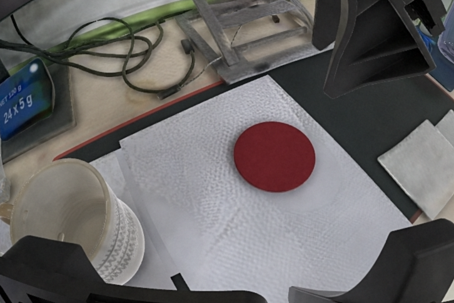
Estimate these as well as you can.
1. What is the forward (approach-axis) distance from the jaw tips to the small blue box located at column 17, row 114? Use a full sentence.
The remaining forward travel before the fingers are even with the small blue box located at column 17, row 114 is 17.1 cm.
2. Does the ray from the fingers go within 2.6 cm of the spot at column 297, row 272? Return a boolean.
false
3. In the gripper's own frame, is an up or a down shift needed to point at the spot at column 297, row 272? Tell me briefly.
It's down in the gripper's frame.
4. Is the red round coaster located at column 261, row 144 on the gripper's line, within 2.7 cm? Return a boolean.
false
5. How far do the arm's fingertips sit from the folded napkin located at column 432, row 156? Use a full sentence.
Measured from the fingertips, the folded napkin located at column 432, row 156 is 28.7 cm away.
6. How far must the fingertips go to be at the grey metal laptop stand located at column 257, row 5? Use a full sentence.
The grey metal laptop stand located at column 257, row 5 is located 41.5 cm from the end effector's fingertips.
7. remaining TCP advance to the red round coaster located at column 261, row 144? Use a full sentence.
The forward offset of the red round coaster located at column 261, row 144 from the gripper's fingertips along the gripper's pointing direction is 15.2 cm.
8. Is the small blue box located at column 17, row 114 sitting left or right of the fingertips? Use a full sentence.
The small blue box located at column 17, row 114 is positioned to the gripper's left.
